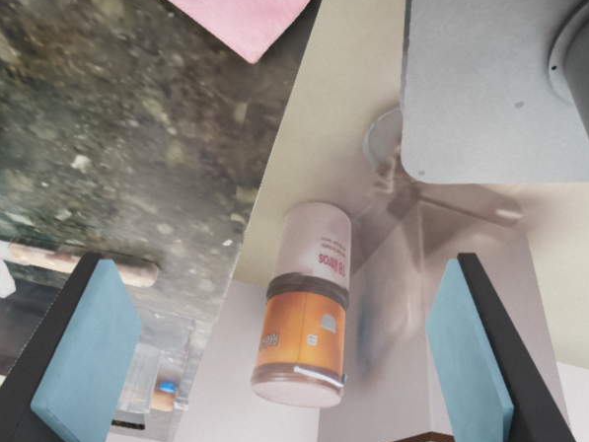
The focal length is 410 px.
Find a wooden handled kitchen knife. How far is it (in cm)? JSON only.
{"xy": [22, 249], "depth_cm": 38.8}
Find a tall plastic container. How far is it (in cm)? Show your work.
Position in the image: (313, 330)
Edge pixels: (263, 324), (344, 338)
Apparent span = sqrt((344 - 263)^2 + (338 - 324)^2) = 82 px
Physical span: about 26.3 cm
Depth = focal length * physical span / apparent span = 410 * 26.3 / 82 = 131.5 cm
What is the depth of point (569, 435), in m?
0.07
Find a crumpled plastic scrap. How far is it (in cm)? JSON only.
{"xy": [1, 273], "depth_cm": 42.8}
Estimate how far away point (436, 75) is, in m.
0.62
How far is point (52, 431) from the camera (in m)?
0.08
